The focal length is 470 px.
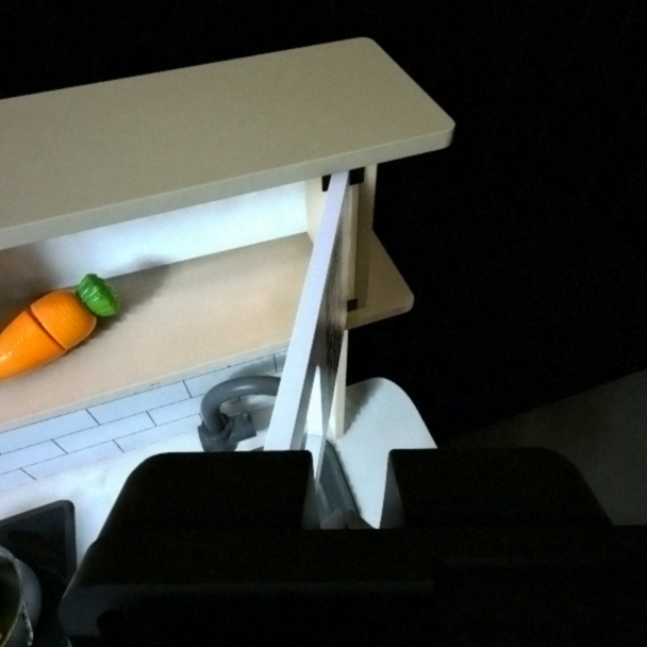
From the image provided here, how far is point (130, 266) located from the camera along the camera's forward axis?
373 millimetres

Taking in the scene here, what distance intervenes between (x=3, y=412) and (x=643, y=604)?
1.157 feet

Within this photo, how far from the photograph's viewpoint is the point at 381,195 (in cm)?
142.7

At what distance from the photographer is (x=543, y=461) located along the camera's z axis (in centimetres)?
5.0

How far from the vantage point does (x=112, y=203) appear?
0.215m

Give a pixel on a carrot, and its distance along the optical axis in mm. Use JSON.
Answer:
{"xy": [26, 353], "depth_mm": 302}

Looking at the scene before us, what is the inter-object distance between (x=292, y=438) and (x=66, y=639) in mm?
452

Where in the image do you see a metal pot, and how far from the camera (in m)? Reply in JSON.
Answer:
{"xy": [20, 596], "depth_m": 0.422}

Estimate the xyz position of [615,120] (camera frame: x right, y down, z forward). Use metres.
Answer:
(0.776, -0.538, 1.262)

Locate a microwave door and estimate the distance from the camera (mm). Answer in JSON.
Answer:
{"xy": [327, 285], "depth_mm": 206}

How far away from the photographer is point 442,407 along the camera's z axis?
1.198 metres

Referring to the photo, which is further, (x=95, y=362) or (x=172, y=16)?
(x=172, y=16)

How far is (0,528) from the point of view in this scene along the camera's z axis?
50.9 cm

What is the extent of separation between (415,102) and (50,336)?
265mm

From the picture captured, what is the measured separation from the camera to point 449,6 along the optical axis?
1061 millimetres

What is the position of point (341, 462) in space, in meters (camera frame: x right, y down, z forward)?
(0.021, 0.162, 0.550)

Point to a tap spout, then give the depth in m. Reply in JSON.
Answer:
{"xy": [216, 417], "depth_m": 0.500}

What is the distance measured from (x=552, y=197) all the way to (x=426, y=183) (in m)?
0.440

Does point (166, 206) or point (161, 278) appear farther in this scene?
point (161, 278)

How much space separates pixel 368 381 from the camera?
61.6 cm

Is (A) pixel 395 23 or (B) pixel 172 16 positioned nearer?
(B) pixel 172 16
